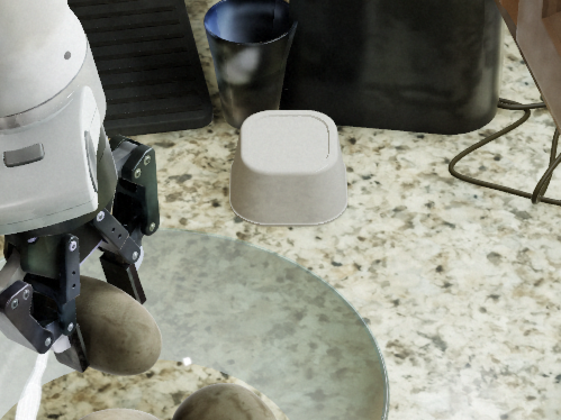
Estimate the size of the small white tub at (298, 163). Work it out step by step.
Real size ≈ 8.2 cm
Edge pixels: (230, 168), (346, 168)
Size in pixels = 346 - 230 = 116 px
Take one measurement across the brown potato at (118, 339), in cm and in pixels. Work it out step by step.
Real size ≈ 5.2 cm
Edge pixels: (118, 288), (118, 376)
Size in pixels = 376 - 288 = 88 px
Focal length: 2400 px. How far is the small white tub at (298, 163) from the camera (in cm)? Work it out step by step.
Distance from the camera = focal length × real size / size in pixels = 2400 × 8.2 / 116 = 169.7 cm
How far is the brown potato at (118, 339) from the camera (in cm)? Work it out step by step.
Distance from the camera = focal length × real size / size in pixels = 2400 × 5.2 / 88 = 141.8 cm
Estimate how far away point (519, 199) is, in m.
1.698
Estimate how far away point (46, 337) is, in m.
1.368
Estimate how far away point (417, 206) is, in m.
1.696
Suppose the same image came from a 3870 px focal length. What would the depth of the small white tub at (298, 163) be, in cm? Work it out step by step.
Distance from the camera = focal length × real size / size in pixels = 3870 × 8.2 / 116 = 273.6 cm
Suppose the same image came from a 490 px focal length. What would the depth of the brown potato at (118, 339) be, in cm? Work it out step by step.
Distance from the camera = focal length × real size / size in pixels = 490 × 5.2 / 88 = 29.0 cm
